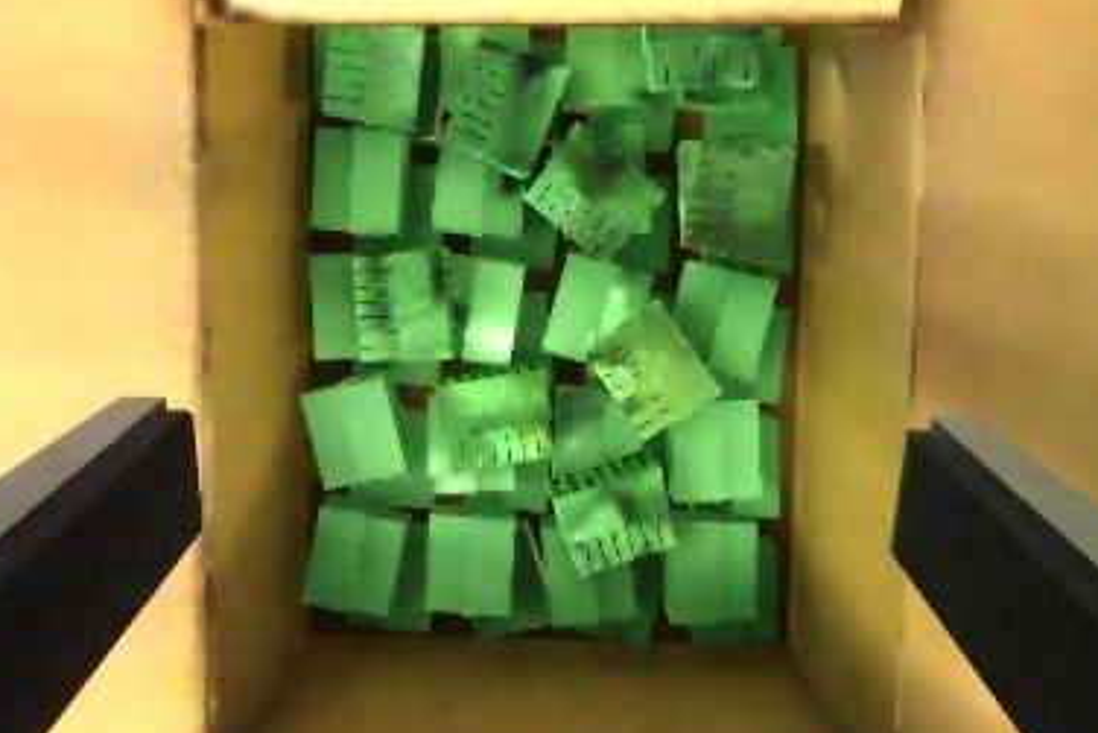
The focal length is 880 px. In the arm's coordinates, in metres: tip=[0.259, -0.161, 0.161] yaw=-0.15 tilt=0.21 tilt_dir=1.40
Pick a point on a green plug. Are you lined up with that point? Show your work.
Green plug: pixel (605, 494)
Where the gripper would land: (542, 340)
Offset right in the picture ≈ 0.015 m
Offset up in the picture ≈ -0.033 m
Picture right, in the arm's axes = (cos(yaw), sin(yaw)) = (cos(-0.15), sin(-0.15)) = (0.989, -0.149)
Picture up, in the arm's axes = (-sin(yaw), cos(yaw)) = (0.149, 0.989)
Move = offset right · picture right + offset up · picture up = 0.015 · (0.989, -0.149) + (-0.033) · (0.149, 0.989) = (0.010, -0.035) m
New position = tip + move = (0.259, -0.161) + (0.010, -0.035) = (0.269, -0.196) m
Length of the move = √(0.010² + (-0.035)²) = 0.036 m
Lined up (within 0.02 m)? 0.036 ≥ 0.02, so no
